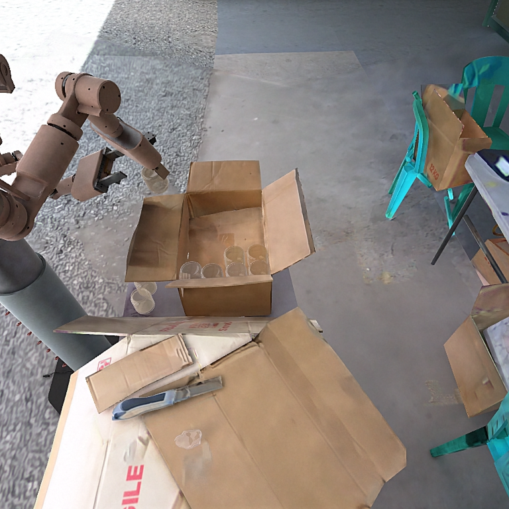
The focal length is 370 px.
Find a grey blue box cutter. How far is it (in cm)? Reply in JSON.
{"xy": [134, 404], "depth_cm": 72.9}
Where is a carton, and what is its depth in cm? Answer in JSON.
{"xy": [469, 341], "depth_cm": 165.2}
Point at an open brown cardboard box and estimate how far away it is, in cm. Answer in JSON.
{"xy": [168, 220], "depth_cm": 115.1}
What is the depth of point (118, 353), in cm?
81.9
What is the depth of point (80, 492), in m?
0.70
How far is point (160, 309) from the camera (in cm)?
118.4
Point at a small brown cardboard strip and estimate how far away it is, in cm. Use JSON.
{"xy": [159, 357], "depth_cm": 80.1}
